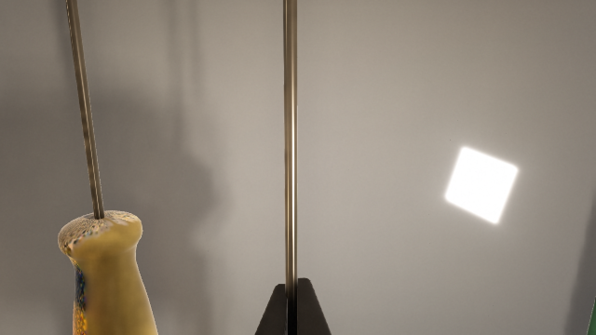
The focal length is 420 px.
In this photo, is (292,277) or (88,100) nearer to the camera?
(292,277)

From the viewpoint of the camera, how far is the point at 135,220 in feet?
0.479

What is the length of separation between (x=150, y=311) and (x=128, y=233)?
0.036 meters

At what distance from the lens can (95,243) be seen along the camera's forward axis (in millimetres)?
132

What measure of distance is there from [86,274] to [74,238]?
1.4cm

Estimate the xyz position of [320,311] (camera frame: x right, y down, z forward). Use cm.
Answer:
(0.5, 3.3, 9.5)

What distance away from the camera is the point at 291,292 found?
0.343 feet

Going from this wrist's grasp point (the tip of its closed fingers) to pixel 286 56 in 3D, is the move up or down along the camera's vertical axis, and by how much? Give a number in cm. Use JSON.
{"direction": "up", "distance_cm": 5.9}

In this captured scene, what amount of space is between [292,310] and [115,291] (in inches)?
2.74

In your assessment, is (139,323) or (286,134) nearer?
(286,134)

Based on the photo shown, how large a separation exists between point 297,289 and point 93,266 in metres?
0.074

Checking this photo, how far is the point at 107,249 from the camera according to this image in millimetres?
134

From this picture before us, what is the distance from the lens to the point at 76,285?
0.141 m

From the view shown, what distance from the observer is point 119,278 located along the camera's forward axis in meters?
0.141

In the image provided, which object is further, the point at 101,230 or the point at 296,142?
the point at 101,230

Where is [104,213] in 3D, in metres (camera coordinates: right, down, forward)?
(-0.067, 0.016, 0.146)

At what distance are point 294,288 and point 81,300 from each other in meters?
0.081

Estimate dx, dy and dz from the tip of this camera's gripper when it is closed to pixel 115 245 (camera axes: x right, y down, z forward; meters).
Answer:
(-0.057, -0.011, 0.019)

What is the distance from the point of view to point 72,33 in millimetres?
126

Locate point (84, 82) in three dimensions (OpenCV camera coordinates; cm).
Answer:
(-6.6, -2.6, 13.0)

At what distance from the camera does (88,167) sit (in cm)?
13.6

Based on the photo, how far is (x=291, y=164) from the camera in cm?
9.6

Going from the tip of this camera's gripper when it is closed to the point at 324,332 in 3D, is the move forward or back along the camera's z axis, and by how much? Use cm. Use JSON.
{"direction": "back", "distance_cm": 2.9}

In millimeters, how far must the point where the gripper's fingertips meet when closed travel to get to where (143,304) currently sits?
66
